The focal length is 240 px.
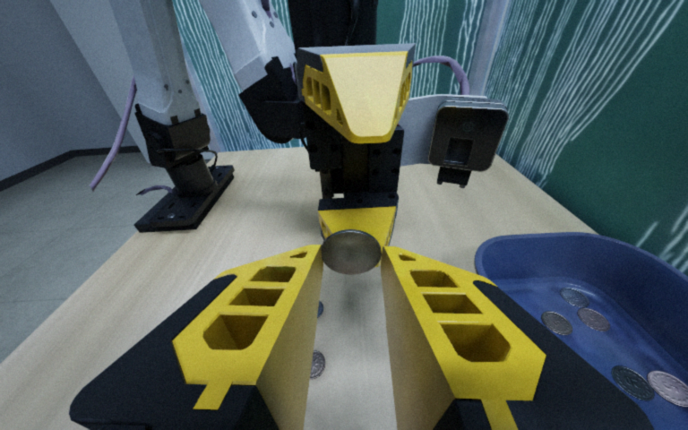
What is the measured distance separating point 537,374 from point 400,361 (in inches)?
1.41

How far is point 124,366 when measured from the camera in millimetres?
39

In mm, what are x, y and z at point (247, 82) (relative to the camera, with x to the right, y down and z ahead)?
(-98, -134, 243)

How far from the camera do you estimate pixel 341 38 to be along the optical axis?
0.629 ft

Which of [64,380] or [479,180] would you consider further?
[479,180]

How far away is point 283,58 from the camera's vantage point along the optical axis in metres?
0.239

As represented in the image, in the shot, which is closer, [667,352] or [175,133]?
[667,352]

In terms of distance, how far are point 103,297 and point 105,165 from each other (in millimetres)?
172

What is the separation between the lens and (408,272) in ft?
0.231

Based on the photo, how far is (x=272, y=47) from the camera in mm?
229

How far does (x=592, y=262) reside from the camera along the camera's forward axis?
248 millimetres

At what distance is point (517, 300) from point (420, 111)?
226 mm

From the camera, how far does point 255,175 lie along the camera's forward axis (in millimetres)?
545

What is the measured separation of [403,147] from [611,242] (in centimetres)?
23.1

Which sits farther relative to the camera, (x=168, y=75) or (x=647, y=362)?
(x=168, y=75)

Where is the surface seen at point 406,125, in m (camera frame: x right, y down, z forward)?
(0.048, -0.068, 0.183)

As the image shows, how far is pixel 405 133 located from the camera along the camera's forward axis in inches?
7.34
